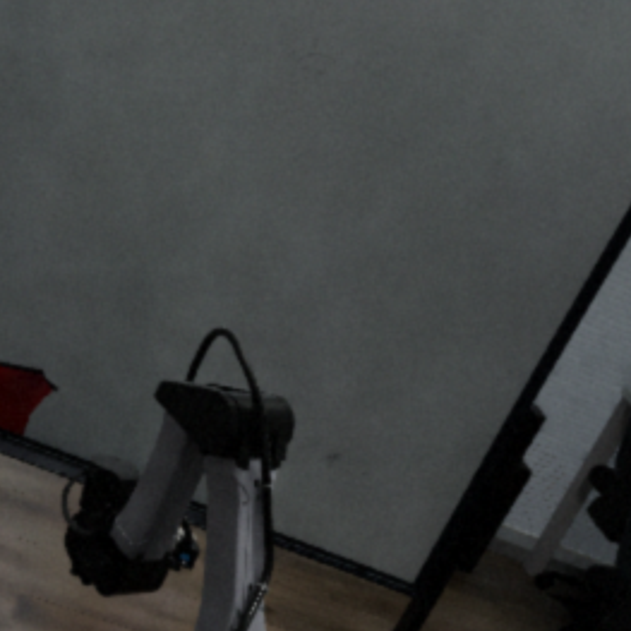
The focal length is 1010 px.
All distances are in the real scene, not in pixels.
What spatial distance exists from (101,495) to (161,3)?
591mm

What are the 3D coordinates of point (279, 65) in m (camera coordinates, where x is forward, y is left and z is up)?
(1.226, 0.045, 0.306)

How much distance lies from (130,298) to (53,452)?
255 millimetres

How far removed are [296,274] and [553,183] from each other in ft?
1.11

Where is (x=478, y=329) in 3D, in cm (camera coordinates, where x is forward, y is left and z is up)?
(138.7, -20.9, -1.6)

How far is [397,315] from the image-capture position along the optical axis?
4.482 feet

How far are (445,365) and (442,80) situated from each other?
0.38m

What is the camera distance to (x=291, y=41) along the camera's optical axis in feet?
3.99

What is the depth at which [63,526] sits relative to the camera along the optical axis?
105.17 inches

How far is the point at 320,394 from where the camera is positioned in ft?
4.58

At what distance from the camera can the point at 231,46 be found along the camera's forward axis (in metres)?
1.21

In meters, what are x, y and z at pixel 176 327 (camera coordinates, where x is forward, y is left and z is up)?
(1.336, 0.186, -0.016)

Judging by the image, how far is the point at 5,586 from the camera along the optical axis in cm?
235.2

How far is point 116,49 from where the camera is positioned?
3.912 feet

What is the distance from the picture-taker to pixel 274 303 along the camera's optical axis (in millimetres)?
1340

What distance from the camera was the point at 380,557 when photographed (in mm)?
1501
